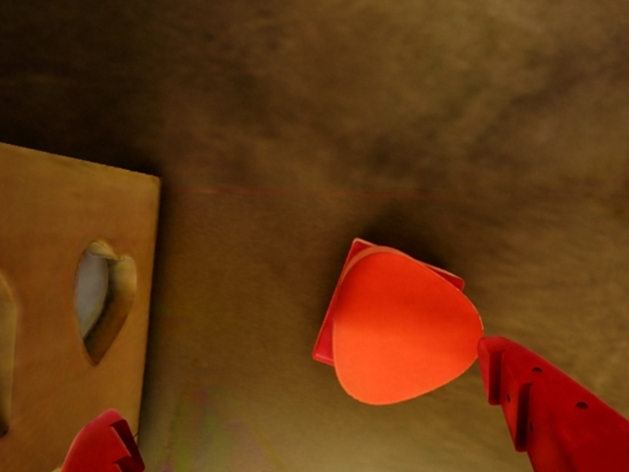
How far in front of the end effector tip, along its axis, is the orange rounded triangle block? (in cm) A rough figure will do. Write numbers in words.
Three centimetres
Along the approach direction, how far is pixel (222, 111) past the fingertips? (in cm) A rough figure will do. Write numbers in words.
Twelve centimetres
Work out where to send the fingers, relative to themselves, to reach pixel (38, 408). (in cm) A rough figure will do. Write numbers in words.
Eight centimetres to the left / three centimetres down / three centimetres forward
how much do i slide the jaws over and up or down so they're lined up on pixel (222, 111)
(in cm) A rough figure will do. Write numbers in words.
Five centimetres to the left / two centimetres up
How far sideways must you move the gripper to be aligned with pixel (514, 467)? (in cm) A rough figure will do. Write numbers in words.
Five centimetres to the right
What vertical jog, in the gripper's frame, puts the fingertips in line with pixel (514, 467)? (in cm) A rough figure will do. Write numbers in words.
Eleven centimetres down
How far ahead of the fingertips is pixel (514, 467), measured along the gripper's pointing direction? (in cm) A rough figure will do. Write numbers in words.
Seven centimetres
